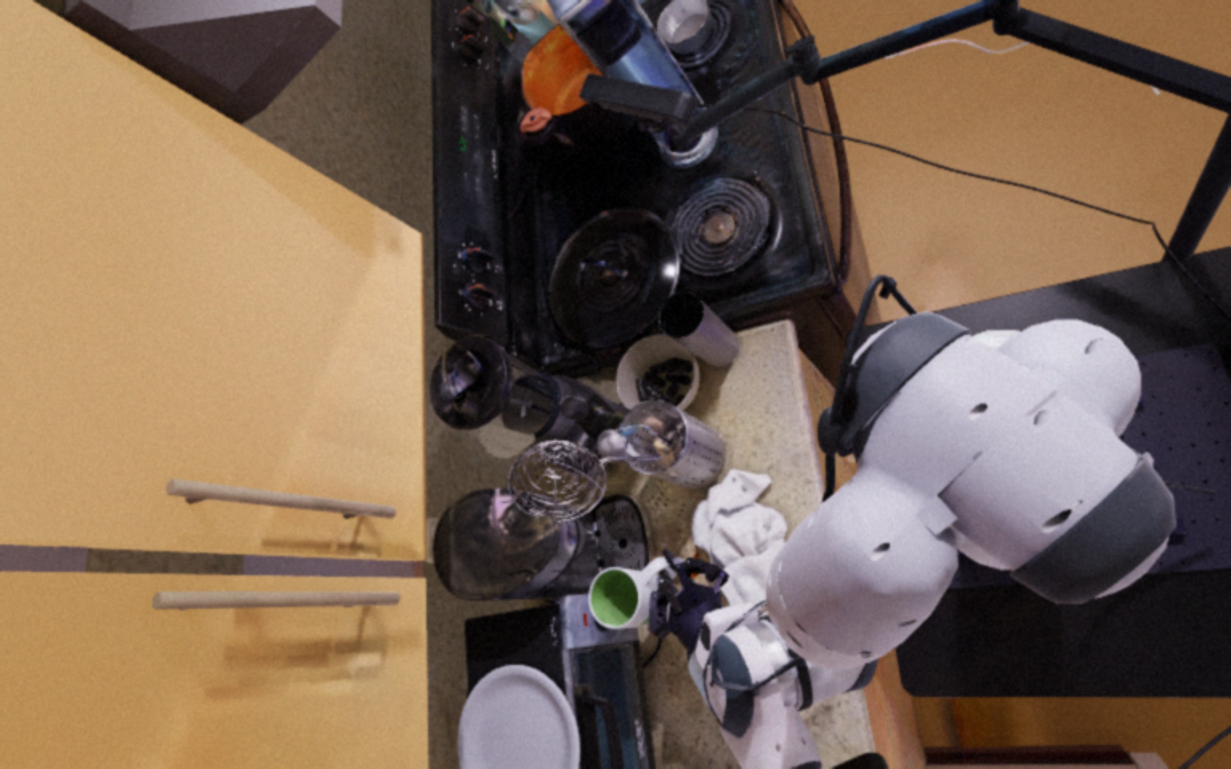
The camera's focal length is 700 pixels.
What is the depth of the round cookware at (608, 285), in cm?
133.6
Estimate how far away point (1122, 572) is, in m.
0.405
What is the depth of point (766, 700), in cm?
70.6
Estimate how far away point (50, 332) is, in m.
0.489
